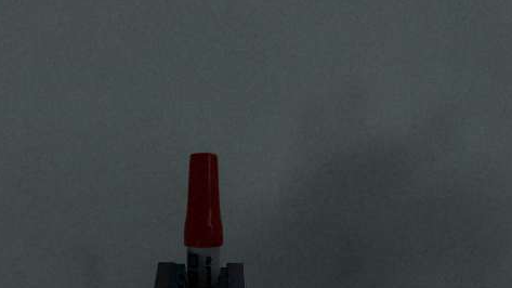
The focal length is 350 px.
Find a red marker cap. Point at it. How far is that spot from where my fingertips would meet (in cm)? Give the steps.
Where the fingertips would meet: at (202, 282), depth ≈ 12.0 cm
Red marker cap: at (201, 230), depth ≈ 11.6 cm
Forward = object depth - fingertip depth = 11.6 - 12.0 = -0.4 cm
Right of the fingertips ≈ 0.0 cm
Down from the fingertips ≈ -1.9 cm
Total distance = √(forward² + right² + down²) = √((-0.4)² + 0.0² + (-1.9)²) = 1.9 cm
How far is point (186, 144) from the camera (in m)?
0.235
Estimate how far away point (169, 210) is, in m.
0.229
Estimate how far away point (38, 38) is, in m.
0.240
